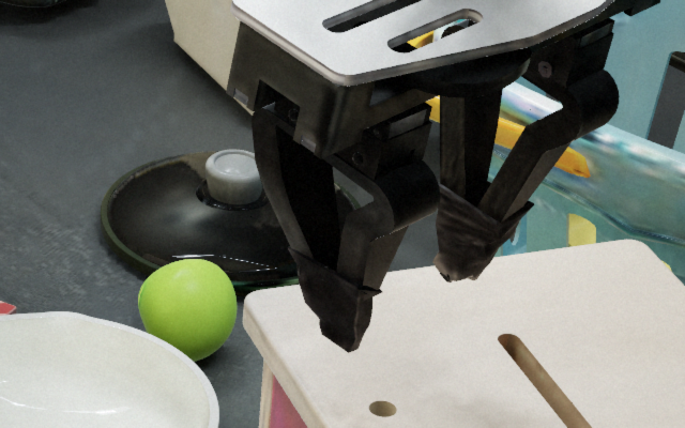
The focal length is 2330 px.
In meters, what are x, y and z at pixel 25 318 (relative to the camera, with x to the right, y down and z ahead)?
(-0.119, 0.039, 0.875)

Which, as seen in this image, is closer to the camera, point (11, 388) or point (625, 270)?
point (625, 270)

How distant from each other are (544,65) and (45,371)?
293 mm

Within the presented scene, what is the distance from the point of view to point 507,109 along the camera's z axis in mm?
857

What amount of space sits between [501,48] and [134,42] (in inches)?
22.69

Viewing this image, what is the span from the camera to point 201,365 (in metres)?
0.914

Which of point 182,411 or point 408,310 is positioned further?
point 182,411

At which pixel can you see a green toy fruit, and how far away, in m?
(186, 308), 0.890 m

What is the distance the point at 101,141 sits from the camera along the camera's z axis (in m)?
1.064

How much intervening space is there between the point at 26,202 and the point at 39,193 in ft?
0.034

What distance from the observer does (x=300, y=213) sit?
64.3 cm

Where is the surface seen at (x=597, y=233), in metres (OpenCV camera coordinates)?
(0.096, 0.007, 0.875)

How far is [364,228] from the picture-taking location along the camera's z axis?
0.622 metres

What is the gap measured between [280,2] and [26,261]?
1.315 ft

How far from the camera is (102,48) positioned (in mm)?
1147

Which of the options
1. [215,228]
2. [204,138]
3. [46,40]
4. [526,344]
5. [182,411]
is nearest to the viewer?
[526,344]

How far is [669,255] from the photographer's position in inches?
33.76

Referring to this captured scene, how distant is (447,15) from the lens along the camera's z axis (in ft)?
1.984
